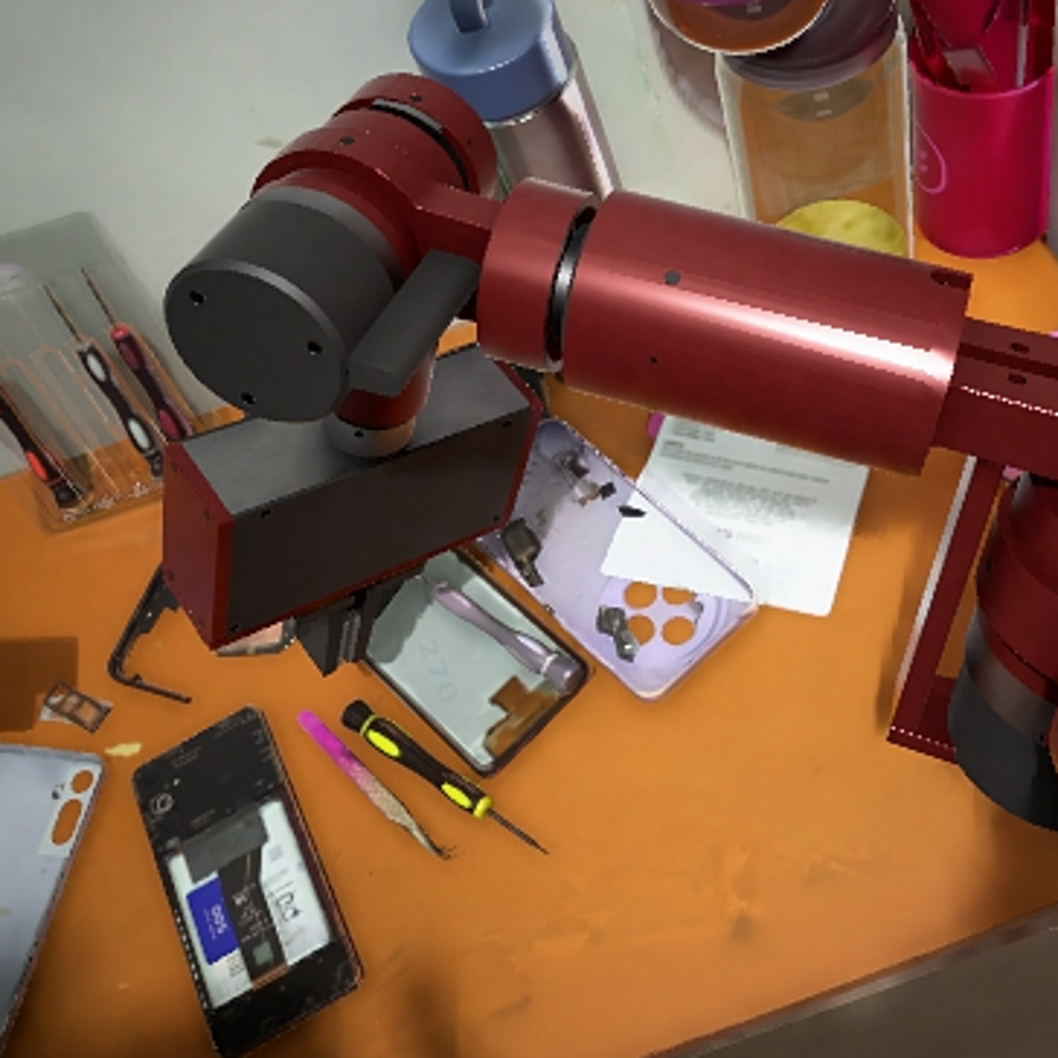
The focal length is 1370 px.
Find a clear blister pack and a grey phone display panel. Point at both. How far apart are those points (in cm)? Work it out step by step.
Clear blister pack: pixel (97, 385), depth ≈ 77.3 cm
Grey phone display panel: pixel (408, 637), depth ≈ 74.4 cm
Difference across the image ≈ 22.9 cm
Depth difference = 77.3 - 74.4 = 2.9 cm
Straight-line distance = sqrt(difference across the image^2 + depth difference^2) = sqrt(22.9^2 + 2.9^2) = 23.1 cm
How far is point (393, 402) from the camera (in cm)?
51.8
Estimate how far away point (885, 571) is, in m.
0.727
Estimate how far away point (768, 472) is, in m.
0.766
